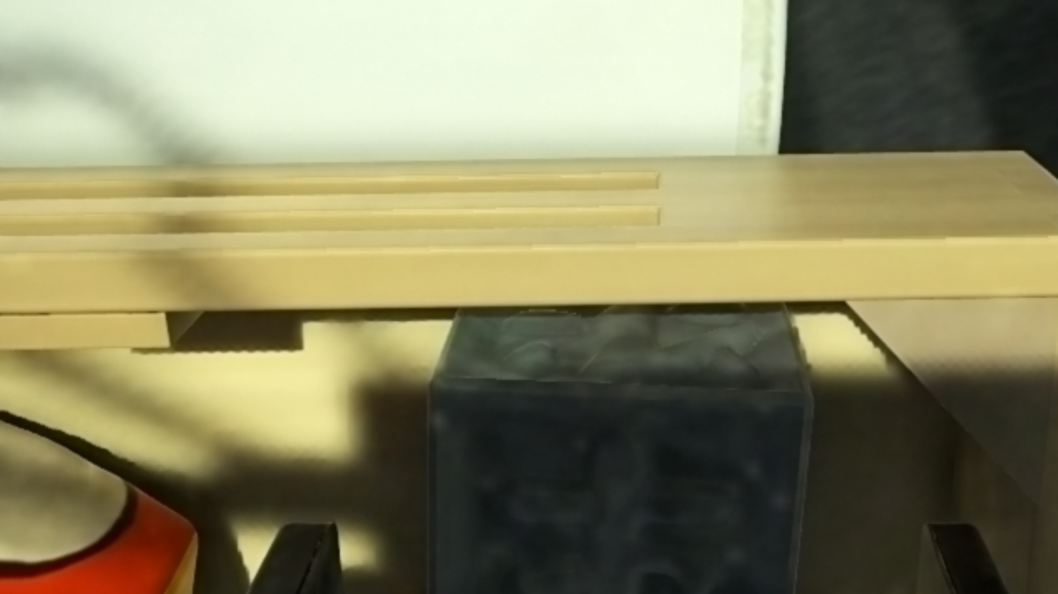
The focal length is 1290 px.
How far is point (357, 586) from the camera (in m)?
0.25
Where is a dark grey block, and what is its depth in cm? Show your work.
Position in the image: (564, 563)
Edge pixels: (426, 512), (803, 512)
Size in pixels = 803 − 426 = 377 px
Real size ≈ 5.4 cm
Distance = focal length × real size ÷ size in pixels = 1290 × 5.4 ÷ 377 = 18.5 cm
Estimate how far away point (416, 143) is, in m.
0.22
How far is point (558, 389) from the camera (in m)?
0.18
